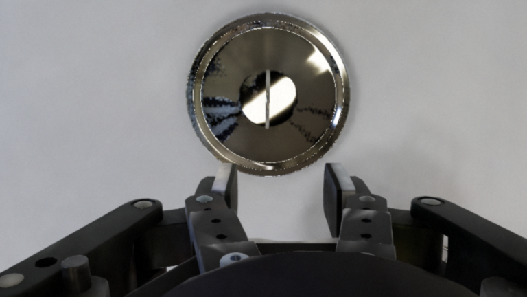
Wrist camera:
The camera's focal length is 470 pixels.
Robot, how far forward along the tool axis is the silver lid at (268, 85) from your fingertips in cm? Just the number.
9.0
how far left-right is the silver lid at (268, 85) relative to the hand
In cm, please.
0.4 left
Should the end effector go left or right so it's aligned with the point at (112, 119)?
left
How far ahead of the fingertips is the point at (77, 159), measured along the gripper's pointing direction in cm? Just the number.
10.7
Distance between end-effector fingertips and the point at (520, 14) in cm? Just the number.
18.8
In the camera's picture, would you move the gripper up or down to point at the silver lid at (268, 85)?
up
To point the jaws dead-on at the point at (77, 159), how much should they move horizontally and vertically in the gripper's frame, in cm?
12.7 left, then 2.0 down
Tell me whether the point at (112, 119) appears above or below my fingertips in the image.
above
